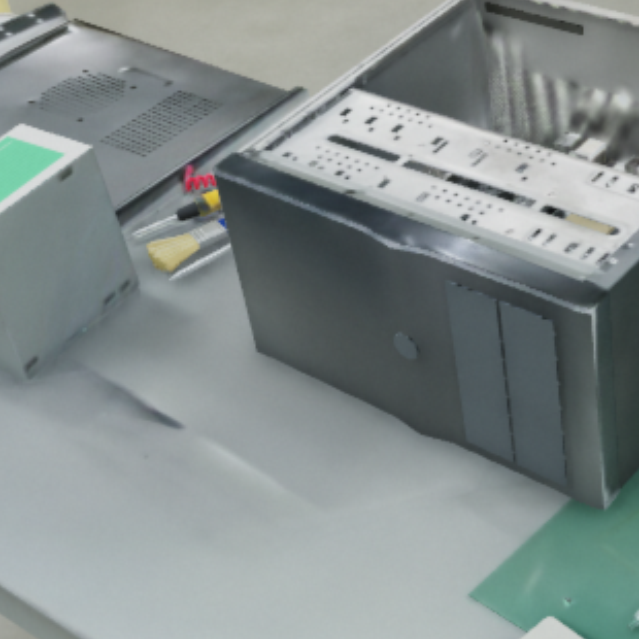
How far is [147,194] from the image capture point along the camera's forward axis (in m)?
1.43

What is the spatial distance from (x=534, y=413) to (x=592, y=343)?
0.09m

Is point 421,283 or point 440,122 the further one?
point 440,122

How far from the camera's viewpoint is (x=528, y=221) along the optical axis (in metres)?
1.04

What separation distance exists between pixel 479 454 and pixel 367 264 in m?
0.17

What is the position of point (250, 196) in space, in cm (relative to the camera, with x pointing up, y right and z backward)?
(9.0, -5.1, -112.6)

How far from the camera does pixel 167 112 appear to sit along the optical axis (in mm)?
1554

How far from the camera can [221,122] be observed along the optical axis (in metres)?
1.52

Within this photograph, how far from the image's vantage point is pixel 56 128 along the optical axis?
61.60 inches

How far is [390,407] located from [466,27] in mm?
368

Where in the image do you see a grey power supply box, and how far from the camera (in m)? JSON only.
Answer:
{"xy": [15, 203], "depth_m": 1.209}

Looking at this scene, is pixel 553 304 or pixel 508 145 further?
pixel 508 145

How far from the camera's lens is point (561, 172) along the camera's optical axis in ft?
3.54

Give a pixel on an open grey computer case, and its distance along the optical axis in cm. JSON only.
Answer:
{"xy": [328, 279], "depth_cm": 111.7}

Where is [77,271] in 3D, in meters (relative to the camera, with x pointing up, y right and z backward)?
(0.040, -0.203, -1.281)

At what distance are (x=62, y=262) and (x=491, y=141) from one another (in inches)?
14.84

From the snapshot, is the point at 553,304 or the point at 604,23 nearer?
the point at 553,304

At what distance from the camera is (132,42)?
1.69 metres

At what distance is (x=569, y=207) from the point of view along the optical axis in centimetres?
104.4
